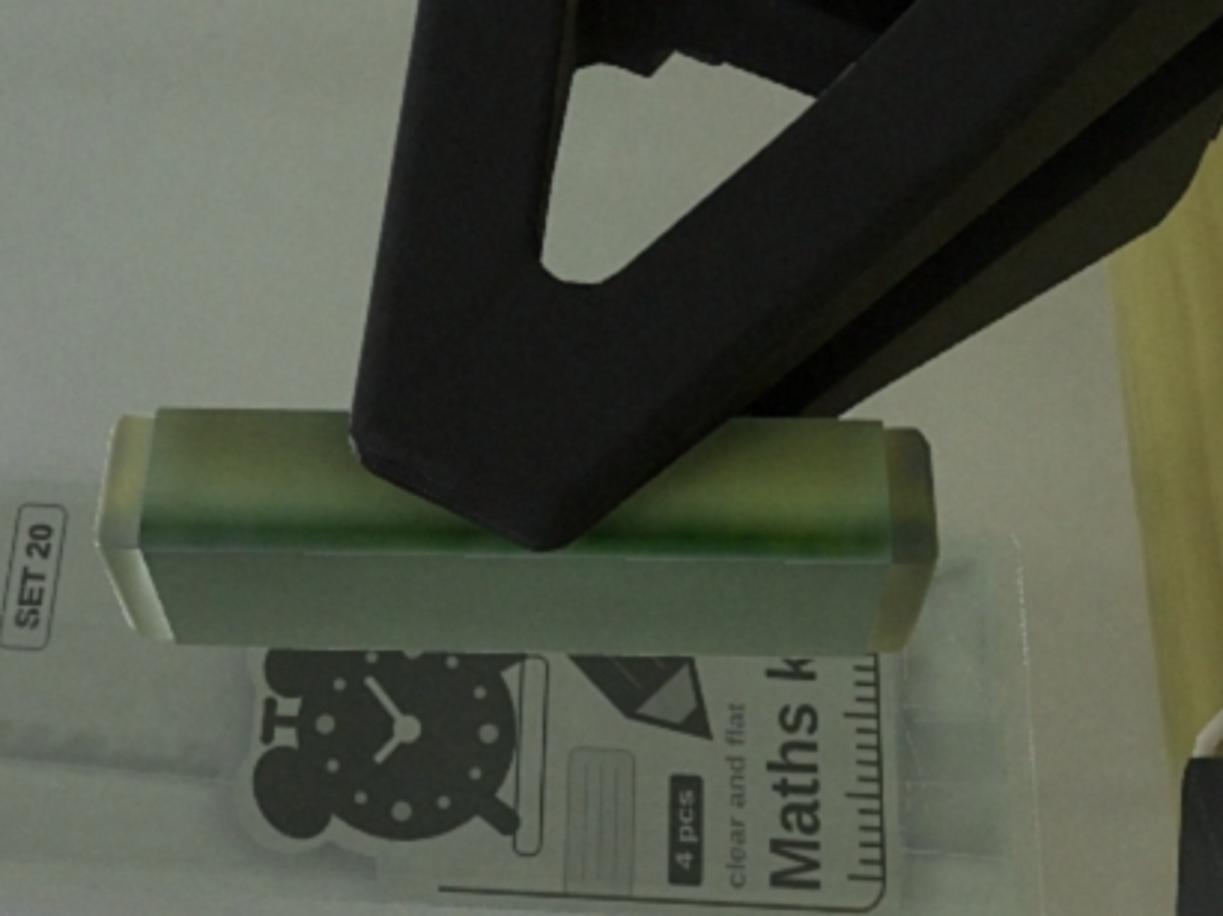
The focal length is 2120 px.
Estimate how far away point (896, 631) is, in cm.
13.4
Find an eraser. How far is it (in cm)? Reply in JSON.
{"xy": [177, 562], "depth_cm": 12.7}
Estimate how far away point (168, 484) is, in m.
0.127
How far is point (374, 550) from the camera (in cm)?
12.5
